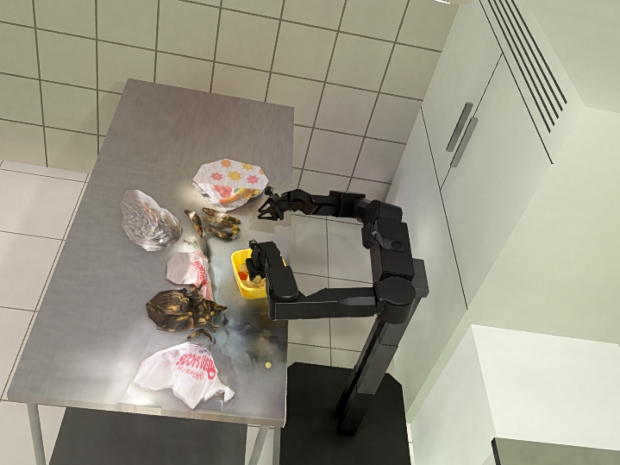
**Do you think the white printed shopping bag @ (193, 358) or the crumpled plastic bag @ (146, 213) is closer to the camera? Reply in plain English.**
The white printed shopping bag is the nearer one.

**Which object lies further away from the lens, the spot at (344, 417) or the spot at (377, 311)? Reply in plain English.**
The spot at (344, 417) is the farther one.

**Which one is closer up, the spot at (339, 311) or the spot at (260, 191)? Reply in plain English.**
Going with the spot at (339, 311).

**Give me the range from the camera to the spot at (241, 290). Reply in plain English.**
Around 2.5 metres.

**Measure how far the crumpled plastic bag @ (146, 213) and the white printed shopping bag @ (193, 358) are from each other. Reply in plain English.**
That's roughly 0.8 metres.

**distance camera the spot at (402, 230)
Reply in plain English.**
2.3 metres from the camera.

